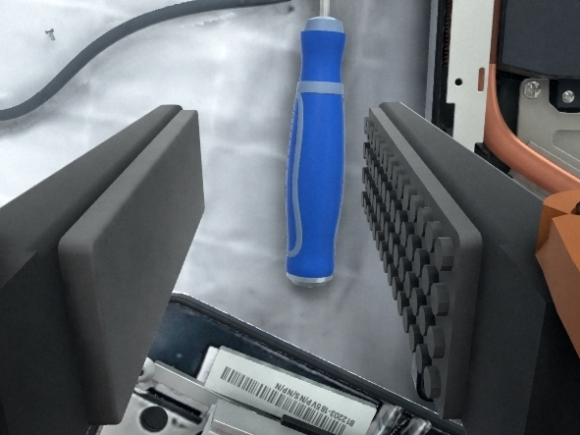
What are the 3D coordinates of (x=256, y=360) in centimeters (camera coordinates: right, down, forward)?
(-1.0, 4.3, 17.5)

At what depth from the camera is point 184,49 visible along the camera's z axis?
22.3 cm

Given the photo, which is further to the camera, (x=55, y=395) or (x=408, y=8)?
(x=408, y=8)

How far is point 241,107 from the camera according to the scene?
225 mm

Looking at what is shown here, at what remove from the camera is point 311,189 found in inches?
8.10

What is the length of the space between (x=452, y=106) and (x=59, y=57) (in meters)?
0.153

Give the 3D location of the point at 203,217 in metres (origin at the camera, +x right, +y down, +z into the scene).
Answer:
(-0.035, 0.000, 0.233)

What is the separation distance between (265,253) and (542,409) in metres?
0.195

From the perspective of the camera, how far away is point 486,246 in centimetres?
4.9

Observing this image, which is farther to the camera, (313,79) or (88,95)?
(88,95)

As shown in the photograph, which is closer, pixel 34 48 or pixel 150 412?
pixel 150 412

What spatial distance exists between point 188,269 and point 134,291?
0.176 meters

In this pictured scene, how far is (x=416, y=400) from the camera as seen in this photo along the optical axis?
237mm

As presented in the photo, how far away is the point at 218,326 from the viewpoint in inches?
6.90

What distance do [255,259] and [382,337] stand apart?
6.0cm

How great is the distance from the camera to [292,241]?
0.214m

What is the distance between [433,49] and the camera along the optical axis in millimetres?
199
